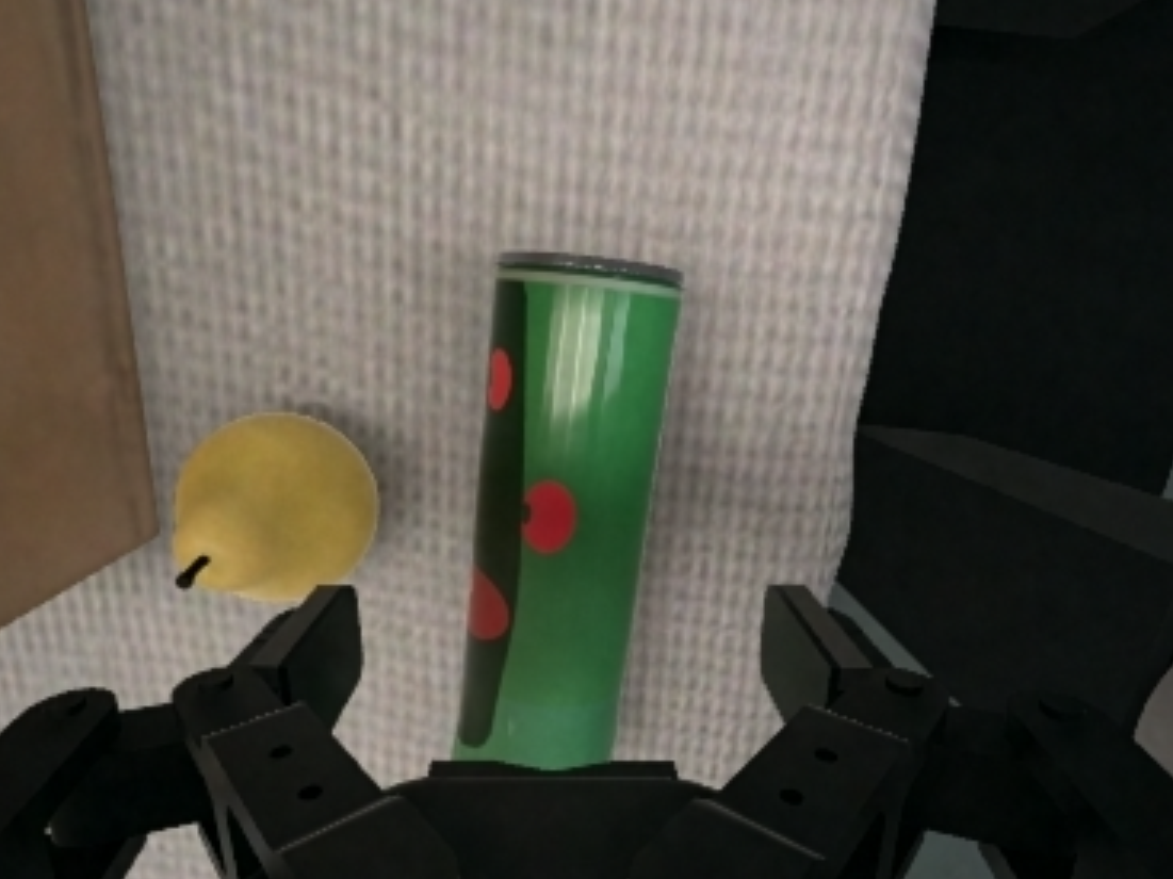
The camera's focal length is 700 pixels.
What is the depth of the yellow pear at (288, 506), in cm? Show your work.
True span ≈ 6.8 cm
Edges: (176, 506), (376, 506)
Span in the image = 376 - 176 = 200 px
Depth = focal length * true span / span in the image = 700 * 6.8 / 200 = 23.8 cm
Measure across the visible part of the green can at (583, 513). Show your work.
True span ≈ 6.3 cm
Edges: (477, 502), (648, 521)
Span in the image = sqrt((648 - 477)^2 + (521 - 502)^2) = 172 px
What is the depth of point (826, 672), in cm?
11.1
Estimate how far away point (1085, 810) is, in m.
0.08
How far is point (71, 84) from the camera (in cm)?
25.3
